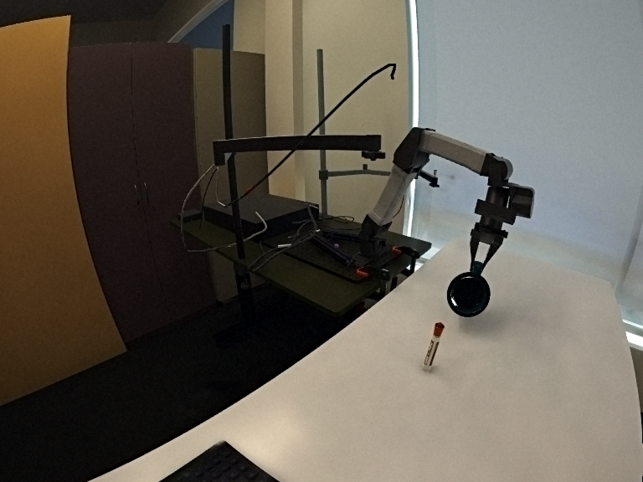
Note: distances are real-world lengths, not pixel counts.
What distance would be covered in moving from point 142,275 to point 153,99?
3.612ft

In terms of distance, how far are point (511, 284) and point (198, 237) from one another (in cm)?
123.8

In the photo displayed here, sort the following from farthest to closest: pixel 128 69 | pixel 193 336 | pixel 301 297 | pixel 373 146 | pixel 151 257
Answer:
pixel 193 336 → pixel 151 257 → pixel 128 69 → pixel 301 297 → pixel 373 146

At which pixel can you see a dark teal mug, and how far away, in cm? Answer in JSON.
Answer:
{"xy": [465, 299], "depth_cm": 66.8}

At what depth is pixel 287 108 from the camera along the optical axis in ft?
5.99

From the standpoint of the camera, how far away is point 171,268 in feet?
5.81

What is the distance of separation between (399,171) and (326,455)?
69.1 centimetres

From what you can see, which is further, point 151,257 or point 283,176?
point 283,176

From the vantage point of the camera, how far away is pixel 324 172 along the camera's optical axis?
4.218 ft

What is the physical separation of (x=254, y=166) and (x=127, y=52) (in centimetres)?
121.9

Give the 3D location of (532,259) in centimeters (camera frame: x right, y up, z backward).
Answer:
(86.0, -7.7, -96.8)

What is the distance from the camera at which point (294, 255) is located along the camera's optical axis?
0.99 meters

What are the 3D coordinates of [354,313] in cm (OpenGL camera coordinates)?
(12.6, -27.7, -108.2)

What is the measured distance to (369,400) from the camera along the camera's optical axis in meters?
0.47

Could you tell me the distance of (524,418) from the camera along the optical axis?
1.204 feet

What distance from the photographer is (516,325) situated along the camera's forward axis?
0.62m

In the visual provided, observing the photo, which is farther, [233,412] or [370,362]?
[370,362]

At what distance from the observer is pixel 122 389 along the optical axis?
1.28 metres
